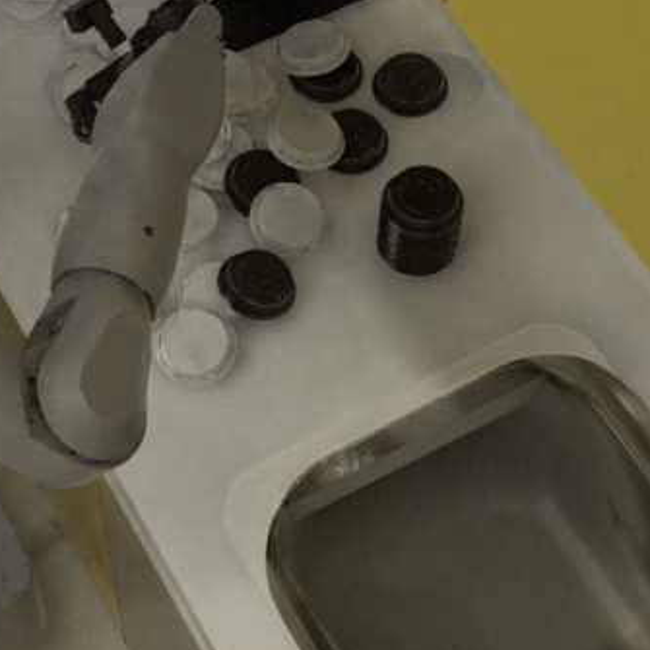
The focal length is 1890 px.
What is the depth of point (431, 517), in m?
2.03
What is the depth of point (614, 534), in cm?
196.0
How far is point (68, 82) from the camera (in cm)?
209.6
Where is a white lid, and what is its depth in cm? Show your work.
Pixel: (187, 352)
Opposite edges: (155, 346), (238, 346)
Size in pixels = 238 − 155 = 83 px
Actual size ≈ 8.5 cm
Distance from the camera = focal length × actual size / size in pixels = 1890 × 8.5 / 83 = 193.6 cm
